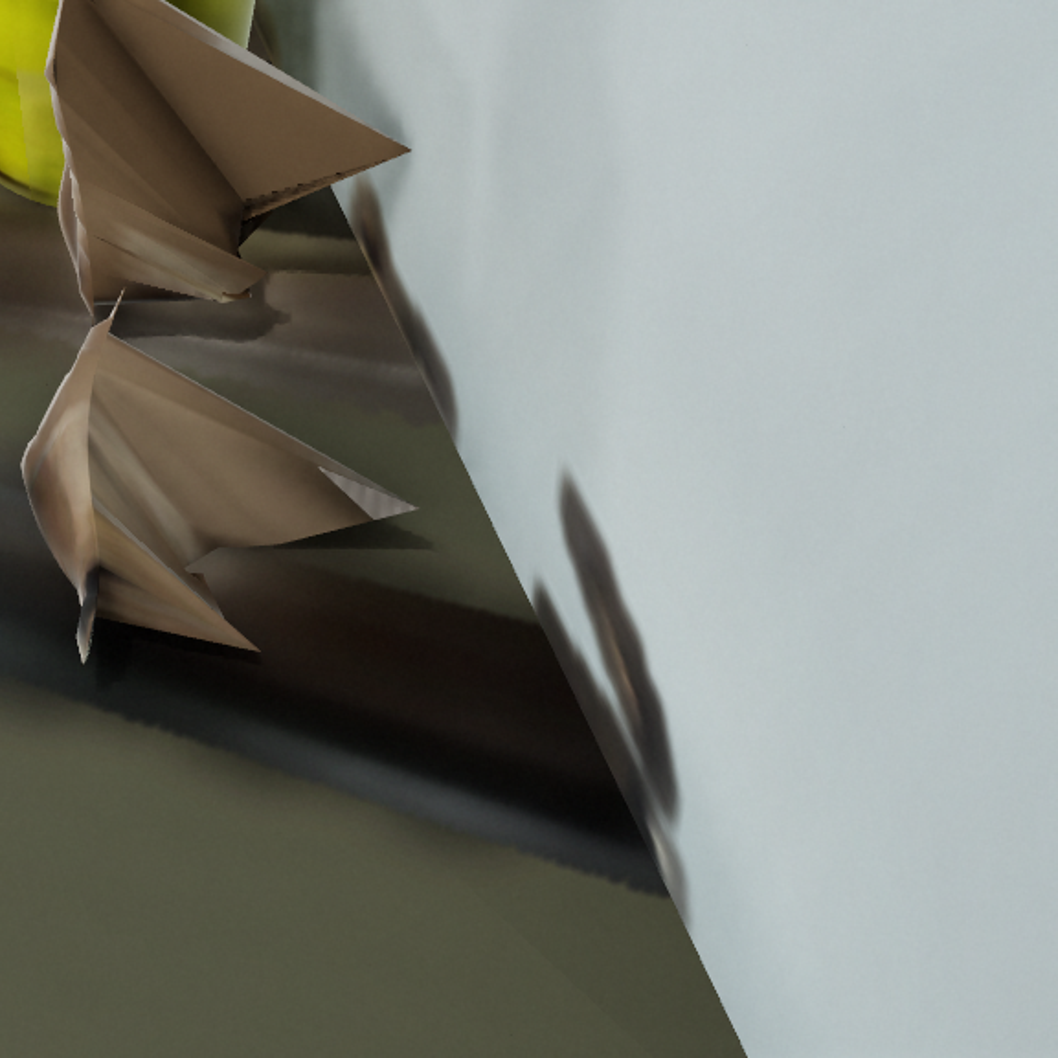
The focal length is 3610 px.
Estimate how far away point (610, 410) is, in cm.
93.6
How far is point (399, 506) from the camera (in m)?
1.04
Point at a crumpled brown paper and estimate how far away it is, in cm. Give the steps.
Pixel: (142, 92)
Edges: (66, 159), (378, 128)
Size in the image = √((378 − 66)² + (159 − 128)²) = 314 px
Real size ≈ 9.3 cm
Depth = focal length × real size / size in the image = 3610 × 9.3 / 314 = 106.9 cm
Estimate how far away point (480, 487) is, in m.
1.07
